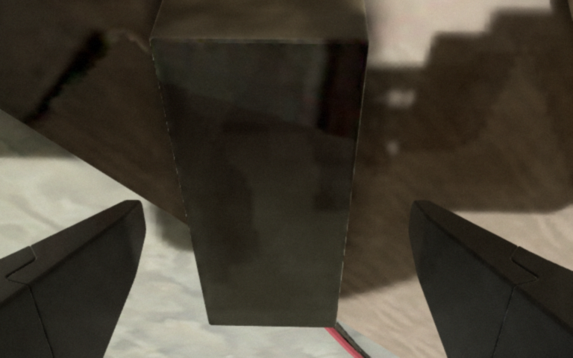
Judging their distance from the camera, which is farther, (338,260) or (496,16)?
(338,260)

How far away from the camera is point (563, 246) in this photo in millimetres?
180

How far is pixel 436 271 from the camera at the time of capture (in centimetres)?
12.5

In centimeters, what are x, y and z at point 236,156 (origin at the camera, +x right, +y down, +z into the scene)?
(-1.1, -0.5, 12.8)

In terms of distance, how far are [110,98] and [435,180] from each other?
0.09 meters

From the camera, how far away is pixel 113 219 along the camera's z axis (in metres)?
0.12

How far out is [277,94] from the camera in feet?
0.38

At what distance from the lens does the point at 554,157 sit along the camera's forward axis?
151mm

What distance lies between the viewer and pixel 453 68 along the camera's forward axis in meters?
0.13

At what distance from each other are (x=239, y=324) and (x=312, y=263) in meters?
0.04

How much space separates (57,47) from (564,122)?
12.4 cm

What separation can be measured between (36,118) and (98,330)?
6.0 cm

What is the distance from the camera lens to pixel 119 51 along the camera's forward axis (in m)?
0.13

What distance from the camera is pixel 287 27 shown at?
0.356ft

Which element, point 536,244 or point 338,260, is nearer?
point 338,260

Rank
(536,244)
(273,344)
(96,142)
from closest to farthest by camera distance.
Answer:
(96,142) → (536,244) → (273,344)

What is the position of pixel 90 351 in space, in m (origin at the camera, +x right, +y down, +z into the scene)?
(-0.040, 0.035, 0.115)

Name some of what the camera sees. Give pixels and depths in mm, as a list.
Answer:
- grey rectangular block (256, 60): 109 mm
- red cord (354, 353): 267 mm
